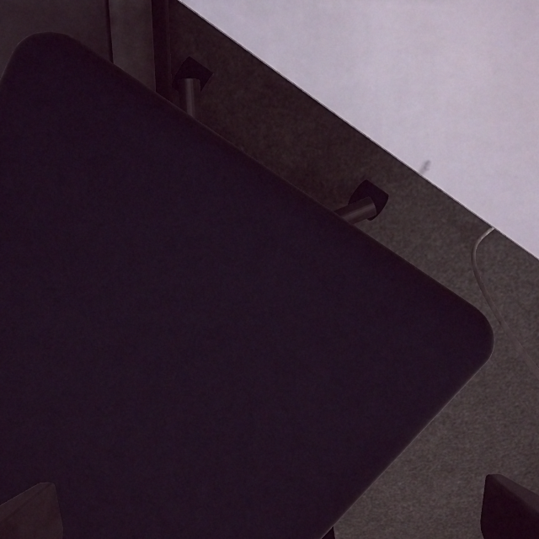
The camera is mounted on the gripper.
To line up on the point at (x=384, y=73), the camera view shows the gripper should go up.
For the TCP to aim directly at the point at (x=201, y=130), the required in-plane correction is 56mm to the left and 62mm up.
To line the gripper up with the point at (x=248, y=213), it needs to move 18mm to the left.
